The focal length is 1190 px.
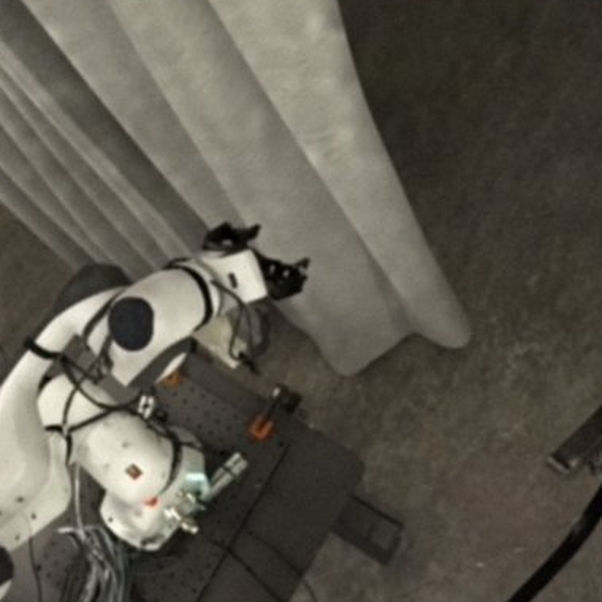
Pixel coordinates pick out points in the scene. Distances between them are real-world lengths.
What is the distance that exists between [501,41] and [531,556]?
1330 millimetres

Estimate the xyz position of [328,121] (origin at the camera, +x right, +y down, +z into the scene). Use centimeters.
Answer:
(3.7, -24.1, 158.3)

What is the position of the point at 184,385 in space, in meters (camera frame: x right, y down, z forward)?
(-0.223, 0.161, 2.285)

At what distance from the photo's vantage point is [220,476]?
2.205 meters

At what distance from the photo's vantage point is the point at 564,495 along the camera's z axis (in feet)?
9.452

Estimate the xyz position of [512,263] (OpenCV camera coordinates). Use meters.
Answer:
(0.532, -0.096, 3.040)

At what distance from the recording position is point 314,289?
2.397 metres

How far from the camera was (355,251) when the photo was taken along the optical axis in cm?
241.3

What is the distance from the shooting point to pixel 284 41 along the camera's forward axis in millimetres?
1384

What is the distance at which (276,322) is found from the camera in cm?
313.5

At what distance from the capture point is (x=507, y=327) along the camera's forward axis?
3004 mm

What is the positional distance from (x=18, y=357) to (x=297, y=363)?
158.1 cm

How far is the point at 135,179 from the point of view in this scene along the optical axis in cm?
219.7

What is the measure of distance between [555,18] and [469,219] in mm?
603

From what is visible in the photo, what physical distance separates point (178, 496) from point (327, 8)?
1.071 m

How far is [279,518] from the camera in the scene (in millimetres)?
2196

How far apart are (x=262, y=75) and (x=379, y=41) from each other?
73.85 inches

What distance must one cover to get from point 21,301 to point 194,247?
0.945 metres
